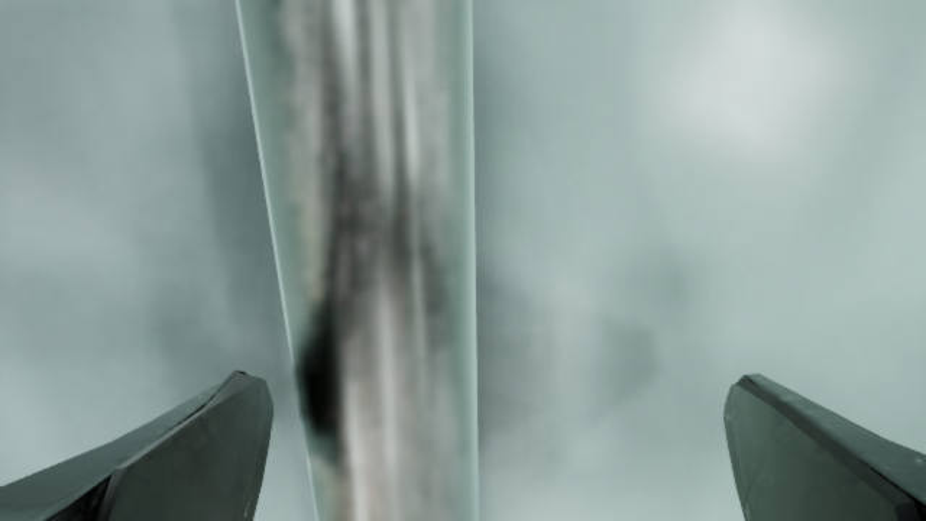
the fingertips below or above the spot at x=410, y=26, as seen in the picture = below
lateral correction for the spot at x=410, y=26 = left
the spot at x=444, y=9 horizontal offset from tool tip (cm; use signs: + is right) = -0.7
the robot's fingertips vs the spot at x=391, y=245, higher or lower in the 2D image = lower
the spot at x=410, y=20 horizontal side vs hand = left
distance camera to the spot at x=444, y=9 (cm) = 10.3
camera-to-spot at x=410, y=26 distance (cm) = 10.1
